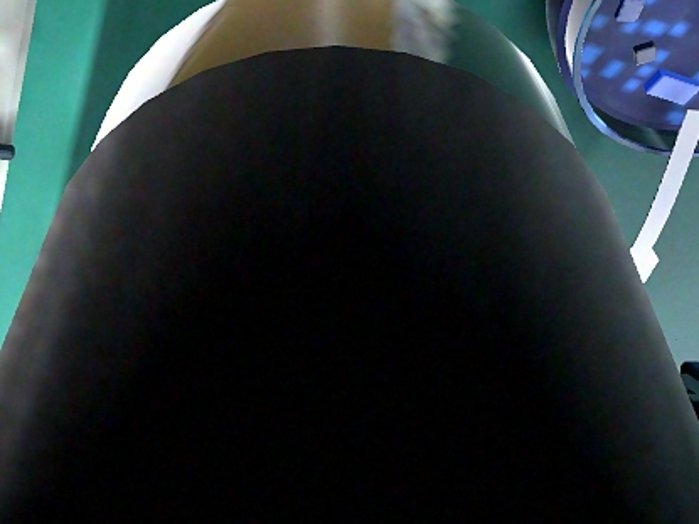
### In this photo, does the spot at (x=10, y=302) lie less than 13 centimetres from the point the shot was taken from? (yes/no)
no

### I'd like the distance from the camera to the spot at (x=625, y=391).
about 7.3 centimetres

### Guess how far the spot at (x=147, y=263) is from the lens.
about 7.8 centimetres

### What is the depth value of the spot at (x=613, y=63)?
about 19.8 centimetres

